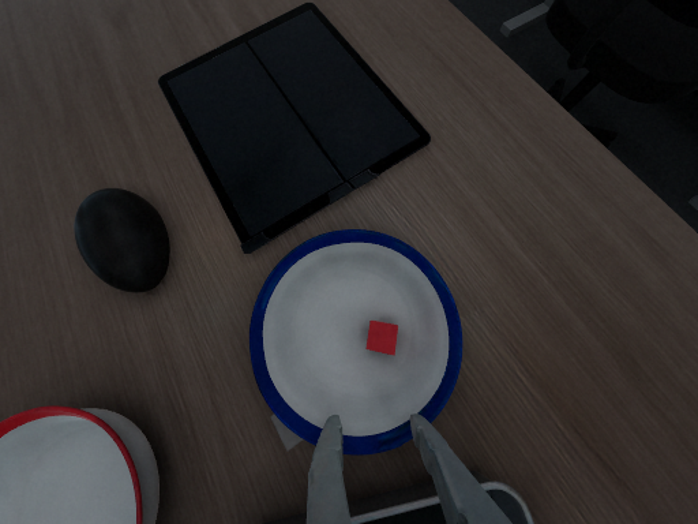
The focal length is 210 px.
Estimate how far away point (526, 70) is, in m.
1.150
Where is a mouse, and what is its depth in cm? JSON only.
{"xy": [113, 228], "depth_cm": 16.7}
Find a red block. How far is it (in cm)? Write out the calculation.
Position in the image: (385, 340)
Opposite edges: (380, 351), (384, 322)
Size in pixels = √((384 − 380)² + (351 − 322)²) = 29 px
Actual size ≈ 2.0 cm
Distance from the camera = focal length × actual size / size in pixels = 210 × 2.0 / 29 = 14.5 cm
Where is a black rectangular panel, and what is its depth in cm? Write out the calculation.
Position in the image: (291, 153)
Opposite edges: (202, 166), (378, 76)
Size in pixels = √((378 − 202)² + (166 − 76)²) = 198 px
Actual size ≈ 21.4 cm
Distance from the camera = focal length × actual size / size in pixels = 210 × 21.4 / 198 = 22.7 cm
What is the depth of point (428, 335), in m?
0.153
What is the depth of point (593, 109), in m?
1.074
